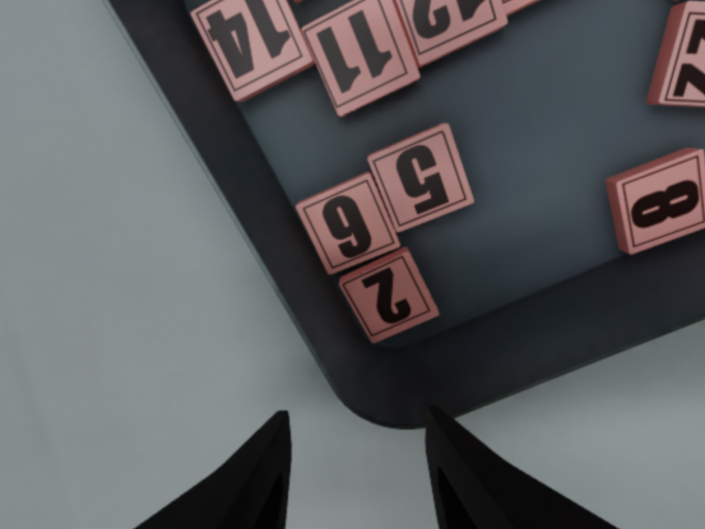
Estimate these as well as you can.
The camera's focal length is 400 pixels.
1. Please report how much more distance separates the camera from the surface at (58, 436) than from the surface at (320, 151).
0.049m
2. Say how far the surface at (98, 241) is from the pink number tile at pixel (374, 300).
0.115m
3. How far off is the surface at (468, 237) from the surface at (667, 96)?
0.078m
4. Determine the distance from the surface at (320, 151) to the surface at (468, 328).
0.092m
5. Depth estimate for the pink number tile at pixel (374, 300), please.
0.158m
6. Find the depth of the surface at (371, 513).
0.210m
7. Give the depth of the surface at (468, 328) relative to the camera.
0.167m
